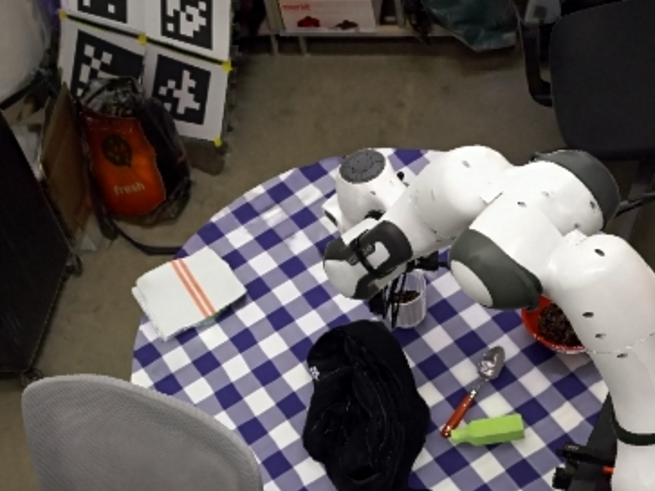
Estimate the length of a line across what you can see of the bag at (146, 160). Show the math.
True size ~ 25.6 cm
Endpoints: (97, 180), (183, 146)
Size in pixels = sqrt((183 - 97)**2 + (180 - 146)**2) = 92 px
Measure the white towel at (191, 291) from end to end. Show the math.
True size ~ 18.2 cm
Endpoints: (146, 314), (232, 271)
Size in pixels = sqrt((232 - 146)**2 + (314 - 271)**2) = 96 px
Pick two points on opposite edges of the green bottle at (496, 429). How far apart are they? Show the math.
True size ~ 11.8 cm
Endpoints: (451, 436), (523, 426)
Size in pixels = sqrt((523 - 451)**2 + (436 - 426)**2) = 73 px
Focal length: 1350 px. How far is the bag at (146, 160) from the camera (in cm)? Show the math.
Distance = focal length * true size / size in pixels = 1350 * 25.6 / 92 = 375.7 cm
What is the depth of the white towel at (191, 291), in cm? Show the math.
Distance = focal length * true size / size in pixels = 1350 * 18.2 / 96 = 255.9 cm
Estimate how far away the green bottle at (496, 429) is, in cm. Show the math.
Distance = focal length * true size / size in pixels = 1350 * 11.8 / 73 = 218.2 cm
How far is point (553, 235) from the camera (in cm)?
152.2
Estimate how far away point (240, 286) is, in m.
2.524
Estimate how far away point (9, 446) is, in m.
3.394
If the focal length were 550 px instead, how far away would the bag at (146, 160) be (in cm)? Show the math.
Distance = focal length * true size / size in pixels = 550 * 25.6 / 92 = 153.0 cm
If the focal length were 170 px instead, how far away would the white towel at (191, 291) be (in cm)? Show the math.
Distance = focal length * true size / size in pixels = 170 * 18.2 / 96 = 32.2 cm
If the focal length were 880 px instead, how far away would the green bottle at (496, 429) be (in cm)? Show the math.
Distance = focal length * true size / size in pixels = 880 * 11.8 / 73 = 142.2 cm
